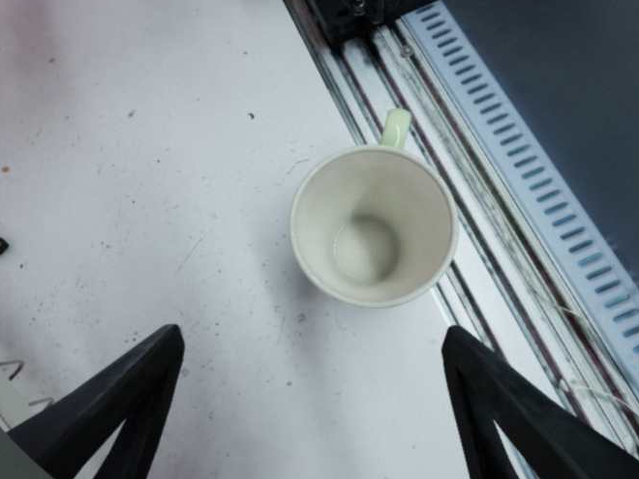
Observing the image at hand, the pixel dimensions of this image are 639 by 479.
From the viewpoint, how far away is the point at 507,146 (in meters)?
0.24

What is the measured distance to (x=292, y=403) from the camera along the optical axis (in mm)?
224

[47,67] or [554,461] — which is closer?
[554,461]

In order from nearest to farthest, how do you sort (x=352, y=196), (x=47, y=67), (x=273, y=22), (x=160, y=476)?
(x=352, y=196), (x=160, y=476), (x=273, y=22), (x=47, y=67)

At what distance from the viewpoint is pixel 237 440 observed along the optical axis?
0.734ft

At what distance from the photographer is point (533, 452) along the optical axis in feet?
0.20

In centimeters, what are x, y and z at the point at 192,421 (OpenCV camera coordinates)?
(-9.6, 13.6, 22.9)

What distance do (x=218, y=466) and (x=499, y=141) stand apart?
335 millimetres

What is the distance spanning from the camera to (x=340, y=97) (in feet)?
0.89

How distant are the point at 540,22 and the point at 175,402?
1.491ft

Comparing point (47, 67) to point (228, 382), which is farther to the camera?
point (47, 67)

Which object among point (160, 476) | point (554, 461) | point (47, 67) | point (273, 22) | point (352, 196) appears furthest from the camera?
point (47, 67)

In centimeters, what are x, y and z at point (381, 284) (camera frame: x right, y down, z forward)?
(4.5, 3.2, 21.1)

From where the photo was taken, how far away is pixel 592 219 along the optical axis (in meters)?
0.23

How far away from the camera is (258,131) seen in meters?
0.26

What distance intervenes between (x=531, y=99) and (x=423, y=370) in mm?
246

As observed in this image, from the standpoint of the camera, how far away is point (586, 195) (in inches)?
9.00

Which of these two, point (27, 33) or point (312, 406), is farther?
point (27, 33)

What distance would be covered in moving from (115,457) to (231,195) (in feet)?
0.66

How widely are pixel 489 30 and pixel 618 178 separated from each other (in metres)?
0.17

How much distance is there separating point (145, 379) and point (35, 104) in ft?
1.22

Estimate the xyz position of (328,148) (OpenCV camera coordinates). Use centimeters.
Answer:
(0.8, -8.1, 25.4)

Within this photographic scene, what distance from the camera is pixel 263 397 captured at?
226 mm
